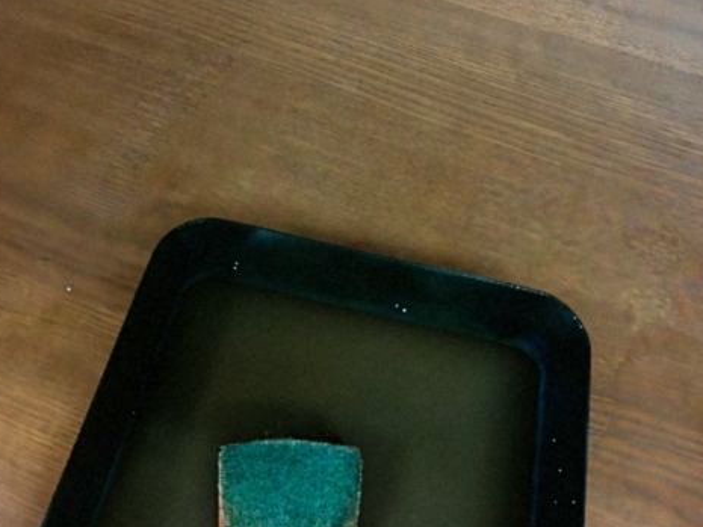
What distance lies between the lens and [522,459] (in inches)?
11.03

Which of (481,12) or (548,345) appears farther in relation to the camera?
(481,12)

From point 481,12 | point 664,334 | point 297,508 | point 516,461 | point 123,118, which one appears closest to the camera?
point 297,508

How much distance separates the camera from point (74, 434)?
0.896 feet

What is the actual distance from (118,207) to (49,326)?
0.071 meters

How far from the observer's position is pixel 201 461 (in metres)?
0.266

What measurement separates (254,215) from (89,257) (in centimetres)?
8.4

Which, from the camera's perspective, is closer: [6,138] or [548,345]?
[548,345]

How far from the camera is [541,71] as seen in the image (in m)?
0.406

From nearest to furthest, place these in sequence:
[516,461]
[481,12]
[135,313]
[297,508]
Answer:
[297,508], [135,313], [516,461], [481,12]

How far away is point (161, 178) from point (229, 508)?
18.0cm

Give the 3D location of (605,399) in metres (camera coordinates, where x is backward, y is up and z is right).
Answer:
(-0.306, -0.063, 0.116)

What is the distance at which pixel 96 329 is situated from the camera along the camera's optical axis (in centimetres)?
29.7

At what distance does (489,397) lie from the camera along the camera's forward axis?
292 mm

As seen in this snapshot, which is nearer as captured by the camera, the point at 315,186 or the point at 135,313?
the point at 135,313

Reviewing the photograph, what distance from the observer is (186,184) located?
1.119 ft

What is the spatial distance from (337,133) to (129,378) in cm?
18.1

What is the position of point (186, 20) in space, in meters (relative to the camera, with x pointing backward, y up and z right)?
(-0.400, 0.150, -0.102)

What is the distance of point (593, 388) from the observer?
30.7 cm

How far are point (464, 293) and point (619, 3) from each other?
0.273 metres

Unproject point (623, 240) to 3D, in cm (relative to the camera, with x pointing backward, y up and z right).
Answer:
(-35.0, 1.2, 14.2)

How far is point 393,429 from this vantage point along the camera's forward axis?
0.922 feet

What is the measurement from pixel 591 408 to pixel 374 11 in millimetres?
271
